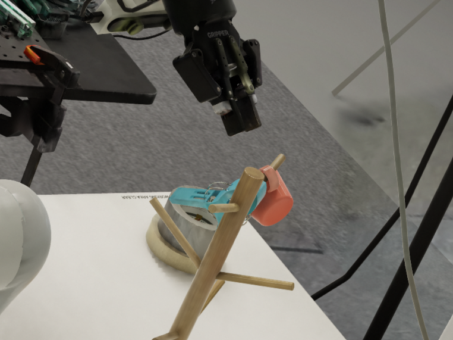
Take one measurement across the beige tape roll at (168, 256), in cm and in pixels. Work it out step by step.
True size ≈ 8.4 cm
Edge pixels: (149, 225), (183, 272)
Size in pixels = √((183 − 149)² + (272 − 225)²) = 58 px
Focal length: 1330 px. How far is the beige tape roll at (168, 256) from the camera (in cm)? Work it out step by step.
Depth = focal length × true size ÷ size in pixels = 1330 × 8.4 ÷ 58 = 192.6 cm
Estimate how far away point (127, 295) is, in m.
1.717
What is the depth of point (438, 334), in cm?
337.2
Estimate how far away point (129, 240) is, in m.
1.824
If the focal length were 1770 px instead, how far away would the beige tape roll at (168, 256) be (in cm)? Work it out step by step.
Depth = focal length × true size ÷ size in pixels = 1770 × 8.4 ÷ 58 = 256.3 cm
